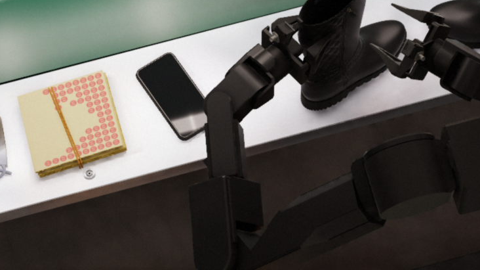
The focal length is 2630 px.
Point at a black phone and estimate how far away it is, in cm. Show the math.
Position in the image: (174, 97)
Edge pixels: (158, 109), (194, 83)
Size in pixels = √((194 - 158)² + (109 - 83)²) = 44 px
Physical size ≈ 8.1 cm
Distance from the camera = focal length × physical size / size in pixels = 2630 × 8.1 / 44 = 484.2 cm
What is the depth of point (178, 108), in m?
4.696
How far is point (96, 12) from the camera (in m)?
4.809
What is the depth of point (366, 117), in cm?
471.4
